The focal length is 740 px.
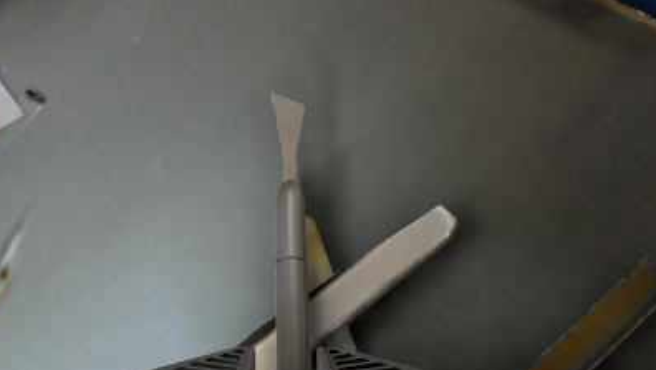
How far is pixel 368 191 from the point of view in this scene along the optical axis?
0.200 m

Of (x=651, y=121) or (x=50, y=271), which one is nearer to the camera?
(x=651, y=121)

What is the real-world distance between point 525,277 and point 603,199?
0.027 m

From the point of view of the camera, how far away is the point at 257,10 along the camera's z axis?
0.815 ft

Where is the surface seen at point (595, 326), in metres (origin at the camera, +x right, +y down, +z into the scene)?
(0.053, 0.028, 0.154)

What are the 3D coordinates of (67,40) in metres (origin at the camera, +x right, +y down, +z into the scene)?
(-0.098, -0.054, 0.268)

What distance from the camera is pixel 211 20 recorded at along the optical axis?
252mm

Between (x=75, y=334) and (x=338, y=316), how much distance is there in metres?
0.077

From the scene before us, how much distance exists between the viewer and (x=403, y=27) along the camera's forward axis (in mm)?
227

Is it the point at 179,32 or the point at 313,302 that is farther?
the point at 179,32

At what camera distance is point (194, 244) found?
0.674ft

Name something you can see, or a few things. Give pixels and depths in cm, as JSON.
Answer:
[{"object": "grey metal paste scraper", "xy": [299, 364], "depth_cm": 16.2}, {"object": "iridescent tweezers", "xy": [627, 299], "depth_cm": 15.5}]

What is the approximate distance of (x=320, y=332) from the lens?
0.564 ft

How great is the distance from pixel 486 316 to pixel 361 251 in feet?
0.113

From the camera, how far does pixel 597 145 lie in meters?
0.190

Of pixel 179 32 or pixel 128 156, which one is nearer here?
pixel 128 156

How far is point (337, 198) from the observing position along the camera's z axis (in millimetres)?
201
